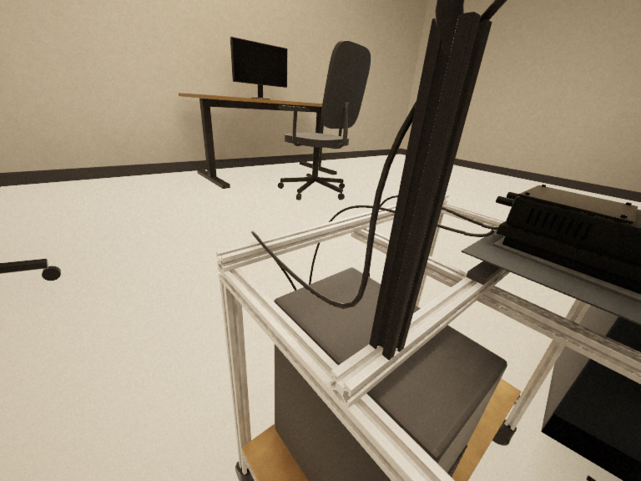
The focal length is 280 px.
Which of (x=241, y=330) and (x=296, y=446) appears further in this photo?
(x=296, y=446)

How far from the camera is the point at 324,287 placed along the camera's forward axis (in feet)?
1.378

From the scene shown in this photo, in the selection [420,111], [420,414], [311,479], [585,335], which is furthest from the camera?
[311,479]

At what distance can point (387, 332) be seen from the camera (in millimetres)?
203

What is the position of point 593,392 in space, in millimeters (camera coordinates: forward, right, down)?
(622, 608, 339)

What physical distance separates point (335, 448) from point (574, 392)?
648 mm

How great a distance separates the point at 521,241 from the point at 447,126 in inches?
9.87

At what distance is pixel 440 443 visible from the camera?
23.3cm

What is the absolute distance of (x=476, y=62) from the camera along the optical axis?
0.440 feet

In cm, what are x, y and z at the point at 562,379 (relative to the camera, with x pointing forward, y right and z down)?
(75.1, 65.0, 37.4)

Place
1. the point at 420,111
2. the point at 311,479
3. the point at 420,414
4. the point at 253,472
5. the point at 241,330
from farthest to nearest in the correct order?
the point at 253,472
the point at 311,479
the point at 241,330
the point at 420,414
the point at 420,111

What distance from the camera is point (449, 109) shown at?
0.135m

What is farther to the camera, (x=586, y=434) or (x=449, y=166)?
(x=586, y=434)

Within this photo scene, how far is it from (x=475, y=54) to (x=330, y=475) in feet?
1.576

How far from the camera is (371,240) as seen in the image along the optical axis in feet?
0.601

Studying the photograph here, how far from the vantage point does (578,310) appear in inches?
19.84

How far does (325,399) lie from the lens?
21.5 centimetres

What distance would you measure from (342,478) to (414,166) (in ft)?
1.296

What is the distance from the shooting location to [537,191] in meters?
0.331

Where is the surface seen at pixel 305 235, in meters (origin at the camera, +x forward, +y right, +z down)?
(0.398, -0.022, -0.007)

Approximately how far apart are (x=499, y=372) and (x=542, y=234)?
15.7 centimetres

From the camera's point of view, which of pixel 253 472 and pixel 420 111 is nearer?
pixel 420 111

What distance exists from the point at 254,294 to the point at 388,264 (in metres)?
0.177
